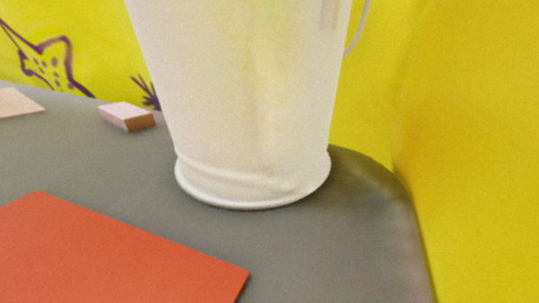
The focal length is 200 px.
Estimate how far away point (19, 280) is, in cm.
6.0
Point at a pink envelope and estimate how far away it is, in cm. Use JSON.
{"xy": [18, 105], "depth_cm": 17.7}
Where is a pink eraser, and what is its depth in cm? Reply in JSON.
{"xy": [133, 115], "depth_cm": 14.7}
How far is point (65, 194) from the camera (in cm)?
9.3
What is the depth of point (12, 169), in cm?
10.7
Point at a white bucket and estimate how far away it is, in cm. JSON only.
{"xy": [231, 10], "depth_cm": 5.3}
